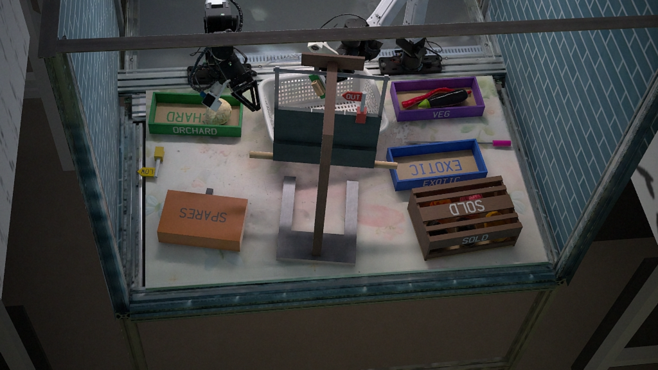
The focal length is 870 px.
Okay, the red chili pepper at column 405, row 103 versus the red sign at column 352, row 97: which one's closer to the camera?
Between the red chili pepper at column 405, row 103 and the red sign at column 352, row 97, the one closer to the camera is the red sign.
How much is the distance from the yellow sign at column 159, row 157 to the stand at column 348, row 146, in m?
Measured in 3D, the distance from the yellow sign at column 159, row 157 to the stand at column 348, row 146 is 0.58 m.
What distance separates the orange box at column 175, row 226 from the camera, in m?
The picture puts the orange box at column 175, row 226 at a depth of 2.33 m.
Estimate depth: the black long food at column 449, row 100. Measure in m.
The picture puts the black long food at column 449, row 100 at a depth of 2.69 m.
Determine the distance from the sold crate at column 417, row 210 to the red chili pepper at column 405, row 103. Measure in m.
The actual distance between the sold crate at column 417, row 210 and the red chili pepper at column 405, row 103 is close to 0.44 m.
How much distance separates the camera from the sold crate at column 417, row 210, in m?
Along the camera's viewing axis, the sold crate at column 417, row 210 is 2.37 m out.
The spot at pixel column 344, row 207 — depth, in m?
The camera's distance to the spot at pixel column 344, row 207 comes out to 2.47 m.
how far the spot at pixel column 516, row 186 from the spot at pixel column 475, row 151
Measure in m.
The distance separating the spot at pixel column 516, row 186 and the spot at pixel column 475, row 151 is roughly 0.16 m.
